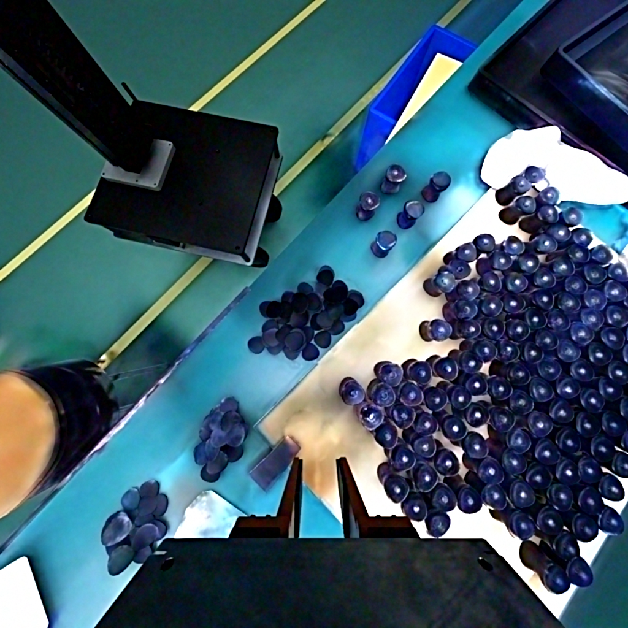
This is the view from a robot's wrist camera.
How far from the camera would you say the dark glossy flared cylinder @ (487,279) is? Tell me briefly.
Roughly 202 mm.
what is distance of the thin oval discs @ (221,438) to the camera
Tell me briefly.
Somewhere near 189 mm.
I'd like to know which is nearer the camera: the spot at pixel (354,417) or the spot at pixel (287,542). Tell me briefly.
That's the spot at pixel (287,542).
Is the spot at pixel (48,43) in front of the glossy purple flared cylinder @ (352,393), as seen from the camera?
No.
